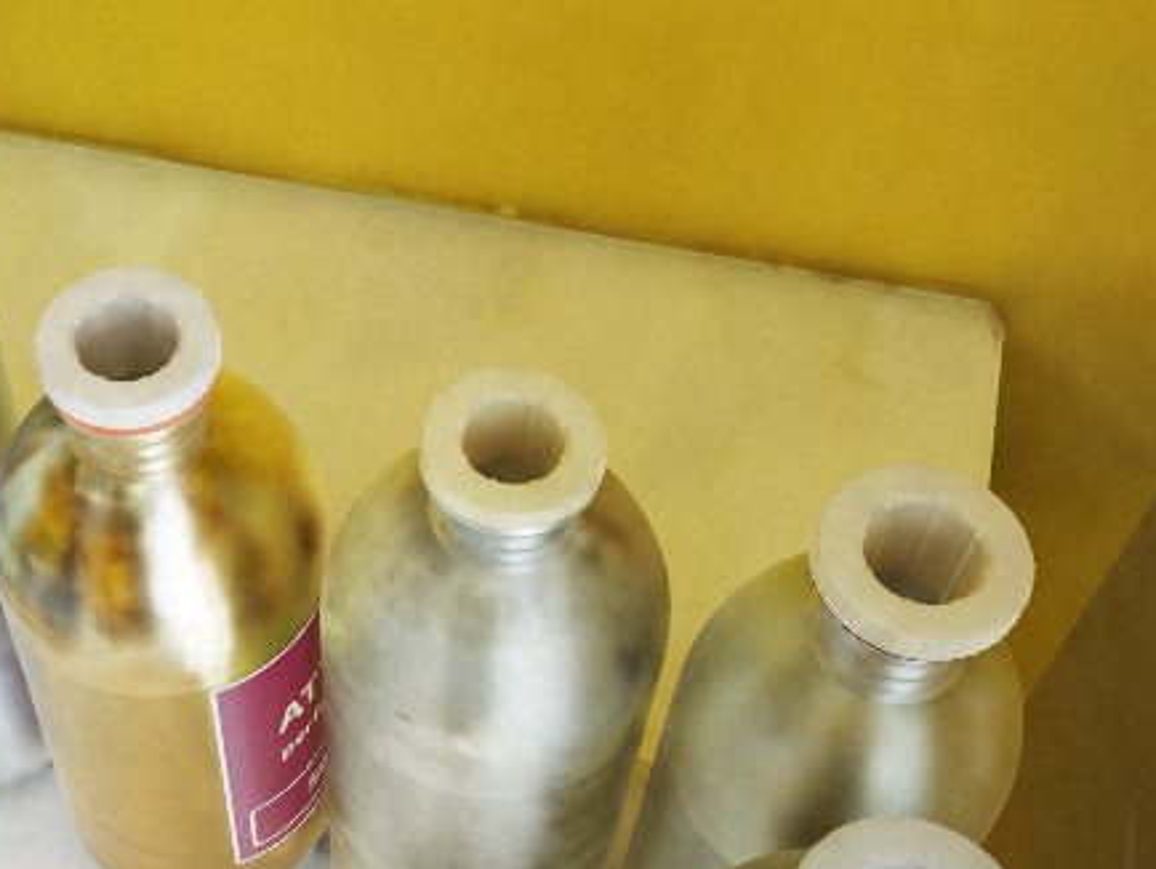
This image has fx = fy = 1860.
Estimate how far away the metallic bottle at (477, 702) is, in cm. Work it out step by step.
True span ≈ 6.8 cm
Edges: (324, 702), (652, 702)
Apparent span = 652 - 324 = 328 px
Distance from the camera = focal length * true span / apparent span = 1860 * 6.8 / 328 = 38.6 cm
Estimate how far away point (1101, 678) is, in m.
0.673
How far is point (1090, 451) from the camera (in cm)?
63.9
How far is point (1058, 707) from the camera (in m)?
0.724
